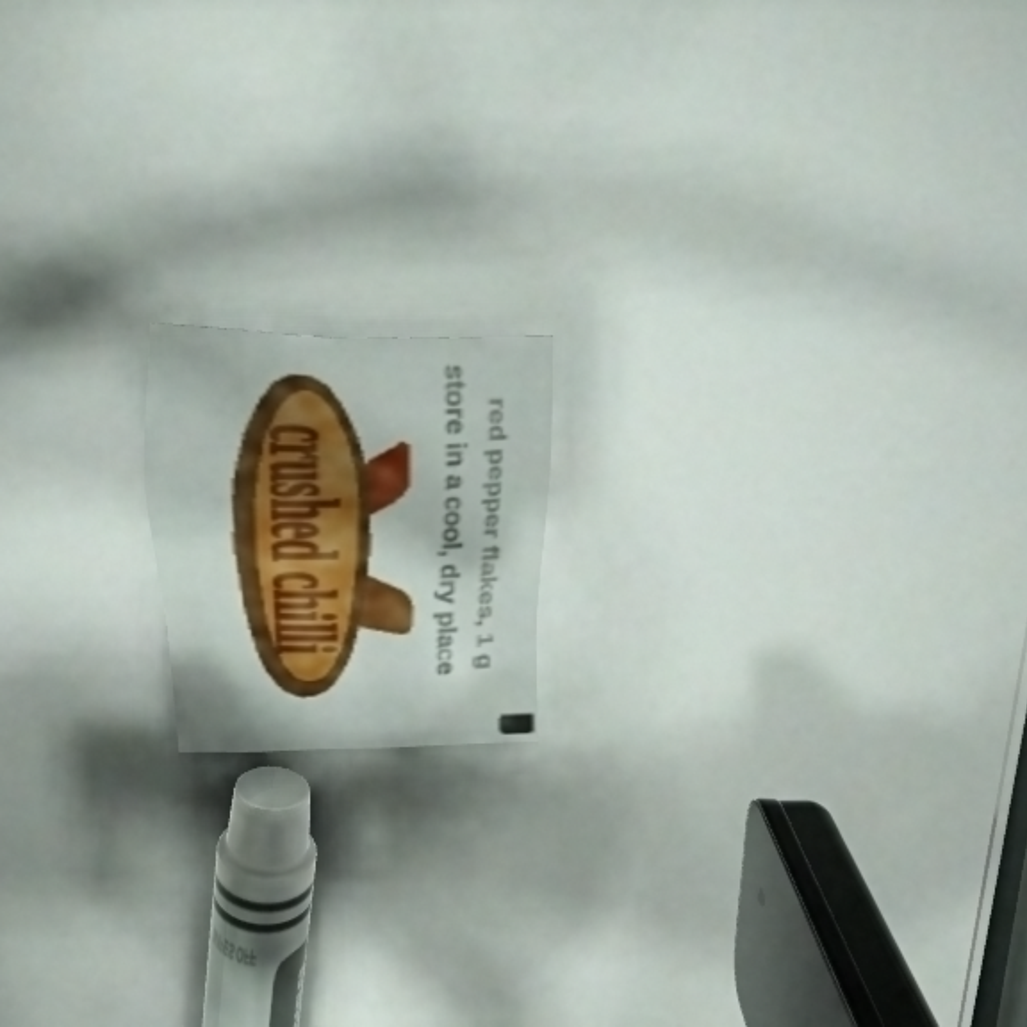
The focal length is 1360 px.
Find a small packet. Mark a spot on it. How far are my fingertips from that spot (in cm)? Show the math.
Where the fingertips would meet: pixel (346, 834), depth ≈ 13.1 cm
Small packet: pixel (403, 496), depth ≈ 17.2 cm
Forward = object depth − fingertip depth = 17.2 − 13.1 = 4.1 cm
Right of the fingertips ≈ 0.7 cm
Down from the fingertips ≈ -3.3 cm
Total distance = √(forward² + right² + down²) = √(4.1² + 0.7² + (-3.3)²) = 5.3 cm
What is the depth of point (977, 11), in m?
0.151
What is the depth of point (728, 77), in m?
0.154
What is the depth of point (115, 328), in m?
0.166
